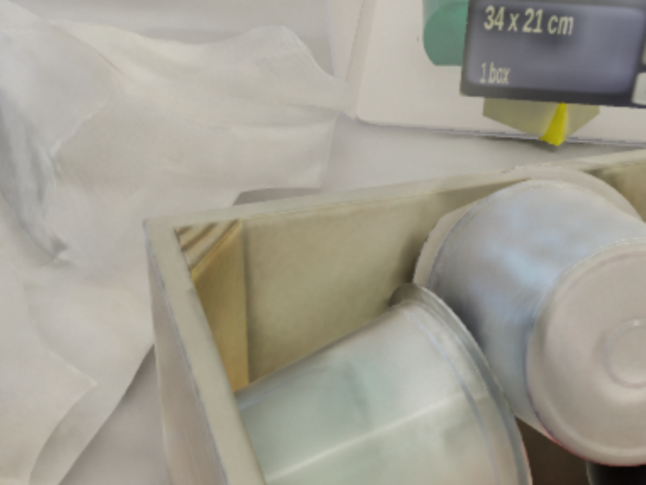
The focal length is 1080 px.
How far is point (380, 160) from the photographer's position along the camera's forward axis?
33.5 cm

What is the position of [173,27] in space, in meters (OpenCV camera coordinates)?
(-0.057, -0.082, 0.417)

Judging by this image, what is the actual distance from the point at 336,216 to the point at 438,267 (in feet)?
0.07

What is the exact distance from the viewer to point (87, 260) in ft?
0.89

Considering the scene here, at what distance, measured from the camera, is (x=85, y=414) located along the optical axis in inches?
9.28

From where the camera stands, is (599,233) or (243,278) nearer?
(599,233)

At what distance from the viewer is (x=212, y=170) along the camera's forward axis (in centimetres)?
27.7

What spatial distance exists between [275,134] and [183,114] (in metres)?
0.03

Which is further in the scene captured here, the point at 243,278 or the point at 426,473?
the point at 243,278

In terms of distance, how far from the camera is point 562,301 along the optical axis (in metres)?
0.16

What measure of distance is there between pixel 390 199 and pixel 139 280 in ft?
0.30

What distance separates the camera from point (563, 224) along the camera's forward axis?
175 millimetres

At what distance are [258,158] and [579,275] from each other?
131 millimetres

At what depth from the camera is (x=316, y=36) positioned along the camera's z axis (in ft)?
1.36

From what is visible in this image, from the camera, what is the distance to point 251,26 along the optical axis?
0.42 metres

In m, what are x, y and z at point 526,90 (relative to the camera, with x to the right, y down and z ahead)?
(0.062, -0.046, 0.327)

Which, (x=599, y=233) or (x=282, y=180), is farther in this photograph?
(x=282, y=180)
